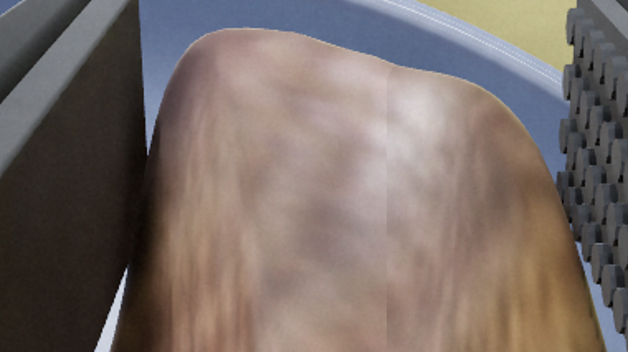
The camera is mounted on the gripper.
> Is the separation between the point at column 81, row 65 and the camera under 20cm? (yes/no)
yes
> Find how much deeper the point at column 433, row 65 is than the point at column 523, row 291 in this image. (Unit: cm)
5.8cm
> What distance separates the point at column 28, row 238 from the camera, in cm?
6.8cm
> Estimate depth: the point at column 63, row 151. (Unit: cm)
7.7cm
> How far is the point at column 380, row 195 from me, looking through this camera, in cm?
9.8cm
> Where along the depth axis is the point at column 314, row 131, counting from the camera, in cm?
10.0cm
